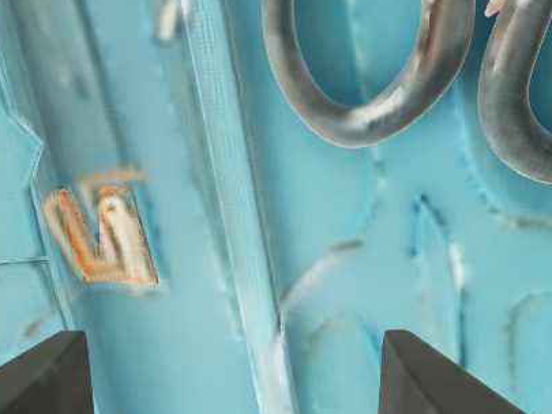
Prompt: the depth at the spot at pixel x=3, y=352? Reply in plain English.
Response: Depth: 186 mm.

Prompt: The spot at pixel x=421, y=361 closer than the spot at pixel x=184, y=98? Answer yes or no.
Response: yes

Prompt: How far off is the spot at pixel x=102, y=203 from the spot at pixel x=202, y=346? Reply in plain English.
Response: Roughly 35 mm.

